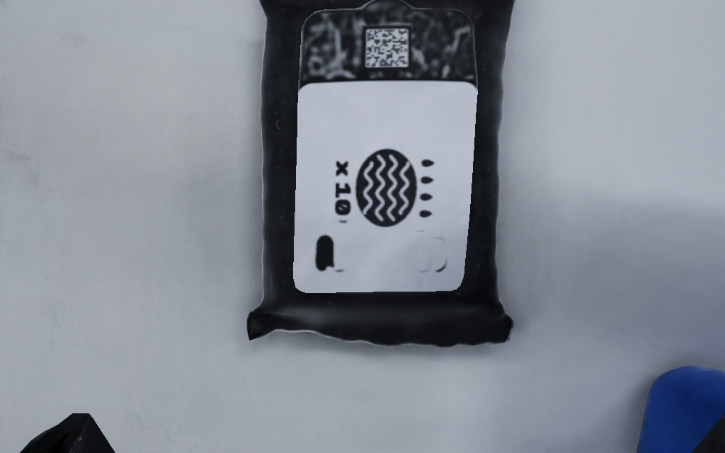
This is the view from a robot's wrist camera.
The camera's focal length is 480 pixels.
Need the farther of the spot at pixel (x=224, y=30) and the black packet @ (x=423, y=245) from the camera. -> the spot at pixel (x=224, y=30)
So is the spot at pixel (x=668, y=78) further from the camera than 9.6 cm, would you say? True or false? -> true
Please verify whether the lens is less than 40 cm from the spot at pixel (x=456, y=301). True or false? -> true
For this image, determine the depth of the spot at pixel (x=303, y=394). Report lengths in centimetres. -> around 18.3 cm
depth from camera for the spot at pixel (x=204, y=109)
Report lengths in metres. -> around 0.180 m
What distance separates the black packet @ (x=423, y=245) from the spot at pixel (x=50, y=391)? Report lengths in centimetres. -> around 15.4 cm
